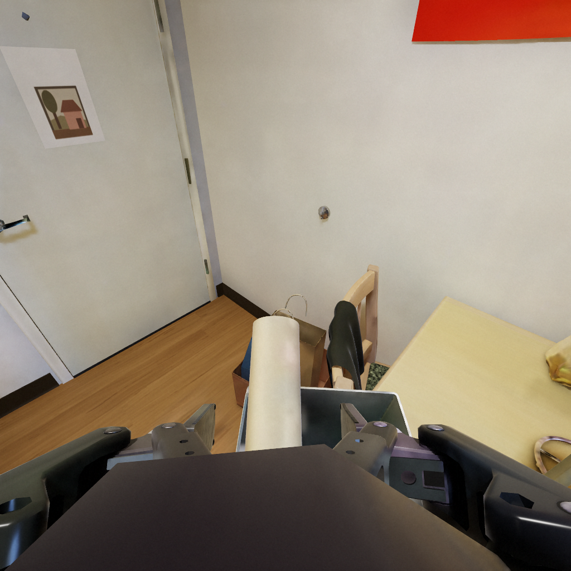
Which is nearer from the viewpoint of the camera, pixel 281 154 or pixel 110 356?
pixel 281 154

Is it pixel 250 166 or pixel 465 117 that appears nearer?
pixel 465 117

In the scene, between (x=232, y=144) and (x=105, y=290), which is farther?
(x=105, y=290)

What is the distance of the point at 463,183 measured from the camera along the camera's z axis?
0.792m

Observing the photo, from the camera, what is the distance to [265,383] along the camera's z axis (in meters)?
0.238

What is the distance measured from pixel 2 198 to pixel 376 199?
134.9 cm

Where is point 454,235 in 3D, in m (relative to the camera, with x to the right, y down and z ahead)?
(0.507, -0.151, 0.865)

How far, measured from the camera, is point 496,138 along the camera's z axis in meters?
0.703

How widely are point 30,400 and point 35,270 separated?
703 millimetres

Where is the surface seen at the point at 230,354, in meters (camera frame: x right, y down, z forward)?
(-0.325, 0.407, 1.691)

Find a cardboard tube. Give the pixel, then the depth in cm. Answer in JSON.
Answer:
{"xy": [278, 347], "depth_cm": 25.4}

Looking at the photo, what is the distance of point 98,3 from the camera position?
102.4 centimetres

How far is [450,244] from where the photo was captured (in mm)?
884

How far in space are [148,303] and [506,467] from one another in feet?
6.014

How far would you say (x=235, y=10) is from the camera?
3.423ft

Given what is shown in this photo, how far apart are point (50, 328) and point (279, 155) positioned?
4.336 feet

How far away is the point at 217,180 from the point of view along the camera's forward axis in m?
1.580

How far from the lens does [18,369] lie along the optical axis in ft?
4.419
